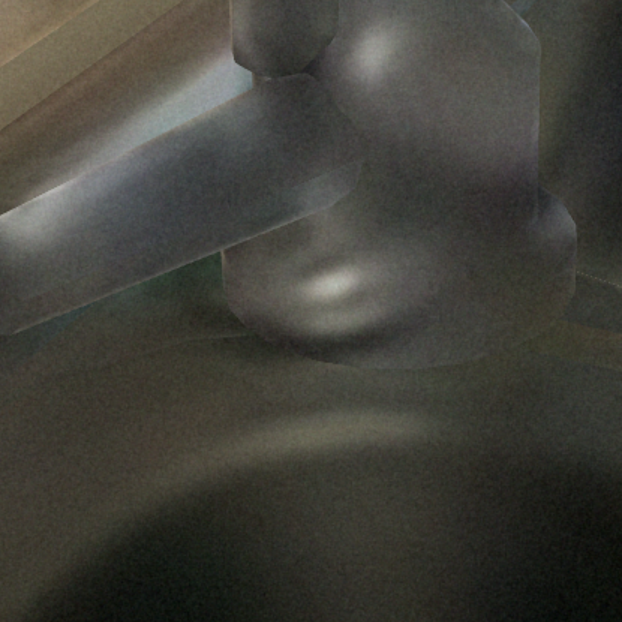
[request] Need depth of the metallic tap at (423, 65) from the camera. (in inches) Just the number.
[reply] 12.4
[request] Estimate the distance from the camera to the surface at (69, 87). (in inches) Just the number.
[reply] 15.8
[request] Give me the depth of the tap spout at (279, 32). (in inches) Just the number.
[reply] 12.5
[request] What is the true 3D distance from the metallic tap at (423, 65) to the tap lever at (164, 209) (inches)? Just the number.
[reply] 1.8
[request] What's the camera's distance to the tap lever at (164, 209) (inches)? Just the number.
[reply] 11.6
